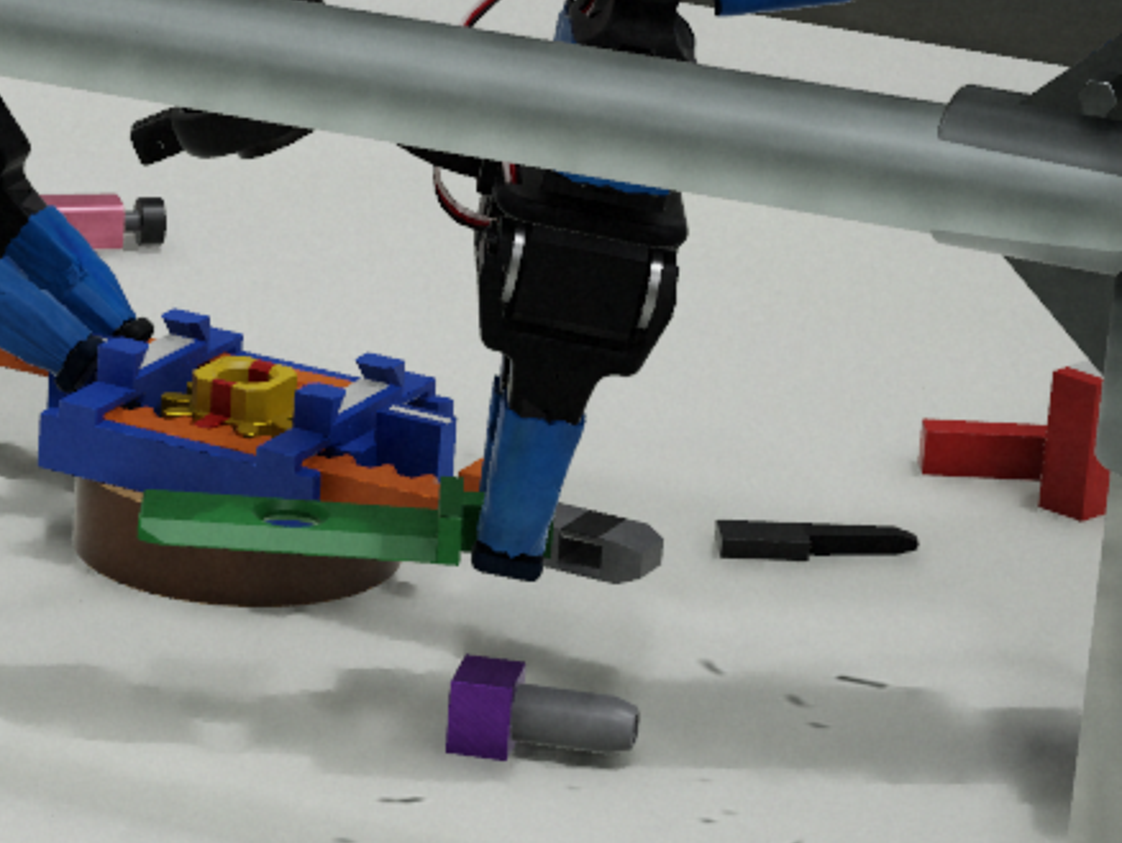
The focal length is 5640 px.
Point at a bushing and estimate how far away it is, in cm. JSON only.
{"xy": [495, 685], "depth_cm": 143.2}
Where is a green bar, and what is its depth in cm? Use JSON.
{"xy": [347, 529], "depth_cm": 141.5}
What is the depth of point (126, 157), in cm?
192.9
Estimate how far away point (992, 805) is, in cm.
142.6
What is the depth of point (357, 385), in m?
1.551
